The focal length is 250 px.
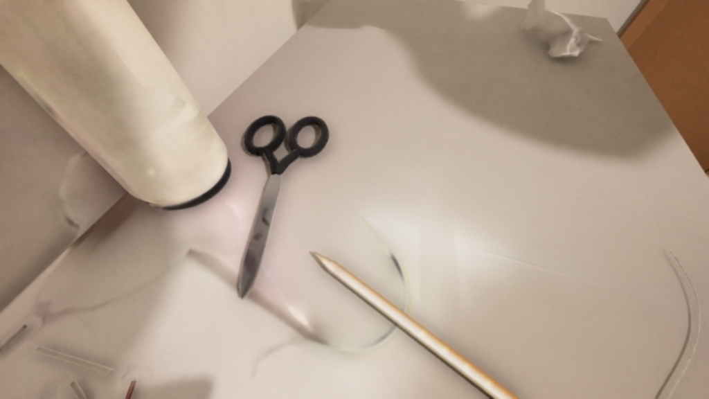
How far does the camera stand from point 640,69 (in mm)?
1134

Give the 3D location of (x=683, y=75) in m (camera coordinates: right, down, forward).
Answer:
(1.443, -0.546, 1.104)

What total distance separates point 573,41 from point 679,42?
148.0 cm

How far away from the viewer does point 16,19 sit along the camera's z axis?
0.067 metres

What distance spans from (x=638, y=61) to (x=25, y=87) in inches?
71.14

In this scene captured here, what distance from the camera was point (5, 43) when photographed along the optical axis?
0.070 meters

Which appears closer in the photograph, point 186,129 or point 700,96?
point 186,129

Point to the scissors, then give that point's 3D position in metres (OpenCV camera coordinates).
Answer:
(262, 226), at (-0.046, 0.013, 0.127)

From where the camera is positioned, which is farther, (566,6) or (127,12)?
(566,6)

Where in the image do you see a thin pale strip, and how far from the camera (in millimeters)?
(57, 355), 96 millimeters

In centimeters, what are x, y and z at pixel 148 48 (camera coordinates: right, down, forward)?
(-7.6, -5.6, 9.3)

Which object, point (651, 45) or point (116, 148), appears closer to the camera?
point (116, 148)

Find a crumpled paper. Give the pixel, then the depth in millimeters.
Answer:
[563,41], 229 millimeters

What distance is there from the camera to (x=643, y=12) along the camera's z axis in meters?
0.988

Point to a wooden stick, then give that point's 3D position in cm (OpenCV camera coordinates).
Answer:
(470,370), at (4.2, 6.2, 9.1)

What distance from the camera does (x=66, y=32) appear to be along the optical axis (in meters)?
0.073

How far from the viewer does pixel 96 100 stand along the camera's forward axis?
86mm

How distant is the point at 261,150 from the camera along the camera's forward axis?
155 mm

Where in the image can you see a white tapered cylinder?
(124,103)

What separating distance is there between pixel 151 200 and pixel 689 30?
180.1cm

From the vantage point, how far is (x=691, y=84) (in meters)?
1.121

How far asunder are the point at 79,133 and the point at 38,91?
0.052 feet
